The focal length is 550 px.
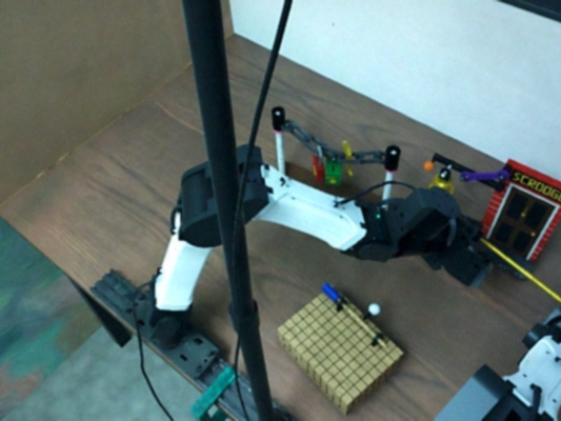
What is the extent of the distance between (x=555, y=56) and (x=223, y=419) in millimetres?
909

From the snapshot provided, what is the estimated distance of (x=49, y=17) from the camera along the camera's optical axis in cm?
112.9

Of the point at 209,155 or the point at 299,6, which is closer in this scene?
the point at 209,155

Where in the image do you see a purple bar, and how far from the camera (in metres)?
(500, 172), 0.957 metres

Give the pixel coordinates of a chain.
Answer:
(279,124)

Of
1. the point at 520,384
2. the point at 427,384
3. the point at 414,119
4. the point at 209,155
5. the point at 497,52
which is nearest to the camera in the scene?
the point at 209,155

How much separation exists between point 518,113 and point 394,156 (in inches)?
12.95

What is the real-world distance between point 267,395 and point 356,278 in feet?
1.33

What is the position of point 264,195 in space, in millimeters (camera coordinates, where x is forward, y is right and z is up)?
(673, -19, 19)

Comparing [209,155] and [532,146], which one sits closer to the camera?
[209,155]

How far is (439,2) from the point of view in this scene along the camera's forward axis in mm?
1097

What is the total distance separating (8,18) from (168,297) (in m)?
0.64

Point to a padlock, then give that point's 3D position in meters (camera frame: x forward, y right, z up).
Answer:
(317, 159), at (1.149, 0.077, 0.106)

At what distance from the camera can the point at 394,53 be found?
1259 mm

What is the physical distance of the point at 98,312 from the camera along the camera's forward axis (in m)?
1.62

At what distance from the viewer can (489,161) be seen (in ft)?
4.14

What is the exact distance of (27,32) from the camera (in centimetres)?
110.7

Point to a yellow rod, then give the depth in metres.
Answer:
(481, 234), 0.950 metres

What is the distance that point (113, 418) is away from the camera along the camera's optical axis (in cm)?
169.5

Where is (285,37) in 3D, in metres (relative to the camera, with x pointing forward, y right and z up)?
(1.469, 0.014, 0.460)

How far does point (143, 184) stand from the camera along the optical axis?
50.20 inches
